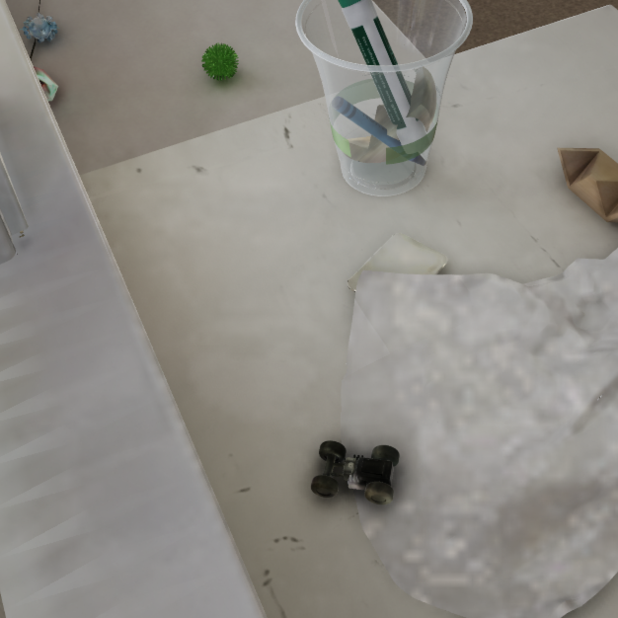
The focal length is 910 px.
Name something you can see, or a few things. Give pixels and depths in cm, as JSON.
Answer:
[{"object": "green marker", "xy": [368, 36], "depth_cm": 50.5}, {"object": "blue flower", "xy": [41, 31], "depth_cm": 103.3}, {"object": "green spiky ball", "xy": [222, 62], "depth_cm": 96.8}, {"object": "tiny toy buggy", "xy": [375, 471], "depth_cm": 41.7}]

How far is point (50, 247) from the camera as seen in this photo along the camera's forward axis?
43.8cm

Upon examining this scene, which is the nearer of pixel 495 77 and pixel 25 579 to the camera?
pixel 25 579

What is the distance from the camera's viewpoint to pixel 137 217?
55.3cm

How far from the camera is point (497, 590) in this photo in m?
0.390

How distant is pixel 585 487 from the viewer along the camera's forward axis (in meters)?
0.416

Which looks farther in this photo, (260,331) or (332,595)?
(260,331)

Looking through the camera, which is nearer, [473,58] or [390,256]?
[390,256]

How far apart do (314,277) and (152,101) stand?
20.88 inches

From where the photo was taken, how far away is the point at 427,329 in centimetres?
48.4

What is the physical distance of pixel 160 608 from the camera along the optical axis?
323 millimetres

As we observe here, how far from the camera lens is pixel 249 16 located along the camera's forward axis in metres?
1.060

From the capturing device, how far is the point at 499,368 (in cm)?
46.5

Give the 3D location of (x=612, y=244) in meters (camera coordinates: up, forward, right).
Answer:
(0.037, 0.516, 0.173)

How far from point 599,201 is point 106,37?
0.712m

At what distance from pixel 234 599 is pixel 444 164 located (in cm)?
33.0

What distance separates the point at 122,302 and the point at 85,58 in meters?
0.697

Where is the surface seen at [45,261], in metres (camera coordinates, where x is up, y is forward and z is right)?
(0.023, 0.433, -0.124)
